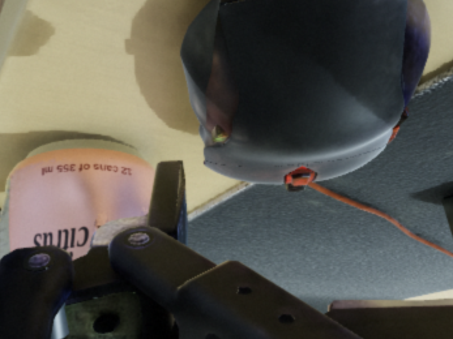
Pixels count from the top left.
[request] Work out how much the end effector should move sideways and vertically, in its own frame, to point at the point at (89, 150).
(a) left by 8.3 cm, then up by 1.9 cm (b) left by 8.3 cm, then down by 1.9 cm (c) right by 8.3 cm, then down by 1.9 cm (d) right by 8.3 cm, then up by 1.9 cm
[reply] (b) left by 8.3 cm, then down by 1.9 cm
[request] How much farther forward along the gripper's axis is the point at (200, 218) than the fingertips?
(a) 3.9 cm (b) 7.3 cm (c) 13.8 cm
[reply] (c) 13.8 cm
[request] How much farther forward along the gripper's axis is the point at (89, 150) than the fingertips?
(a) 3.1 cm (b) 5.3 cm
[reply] (b) 5.3 cm
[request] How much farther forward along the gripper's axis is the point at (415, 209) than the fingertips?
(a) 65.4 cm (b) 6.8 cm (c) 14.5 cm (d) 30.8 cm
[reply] (c) 14.5 cm
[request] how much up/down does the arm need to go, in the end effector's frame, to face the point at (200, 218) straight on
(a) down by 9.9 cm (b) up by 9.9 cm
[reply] (a) down by 9.9 cm
